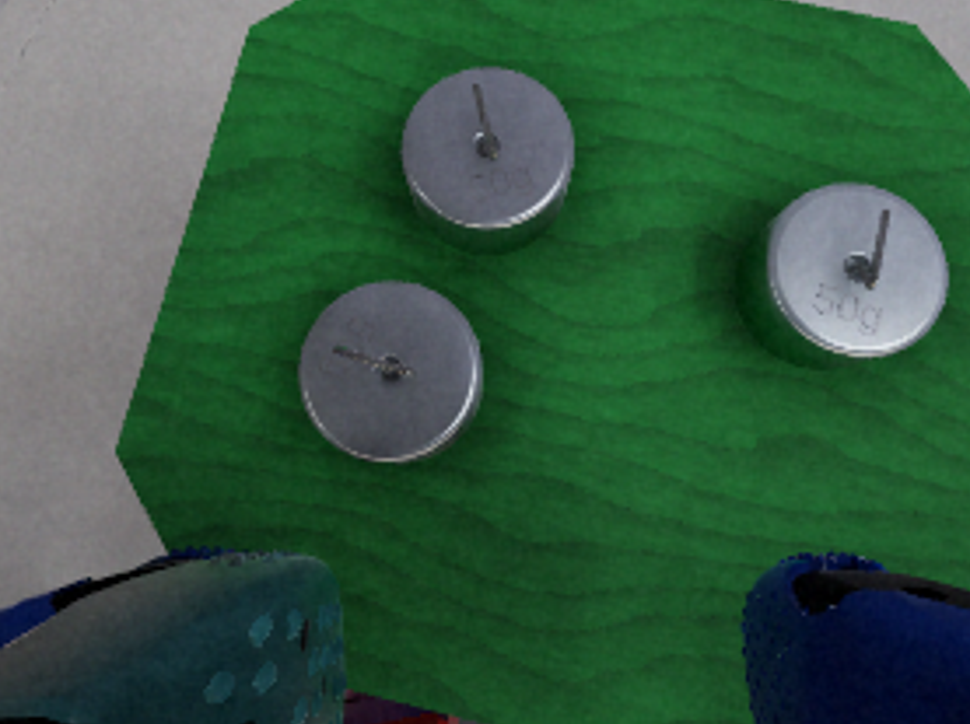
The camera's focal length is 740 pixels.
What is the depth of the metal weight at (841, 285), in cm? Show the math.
Physical size ≈ 2.4 cm
Endpoints: (814, 189), (864, 363)
Size in the image = √((864 − 814)² + (363 − 189)²) = 181 px
Distance = focal length × physical size ÷ size in the image = 740 × 2.4 ÷ 181 = 9.8 cm
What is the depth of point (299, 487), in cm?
11.0
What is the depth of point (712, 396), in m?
0.11
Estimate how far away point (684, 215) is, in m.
0.12
